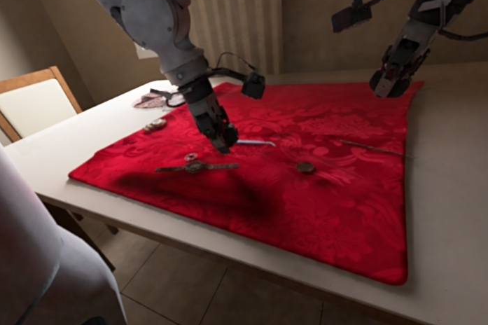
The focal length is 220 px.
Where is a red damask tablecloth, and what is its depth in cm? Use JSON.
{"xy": [354, 216], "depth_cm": 33.0}
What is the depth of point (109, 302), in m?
0.216
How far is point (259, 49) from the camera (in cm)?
123.6
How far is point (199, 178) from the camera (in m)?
0.474
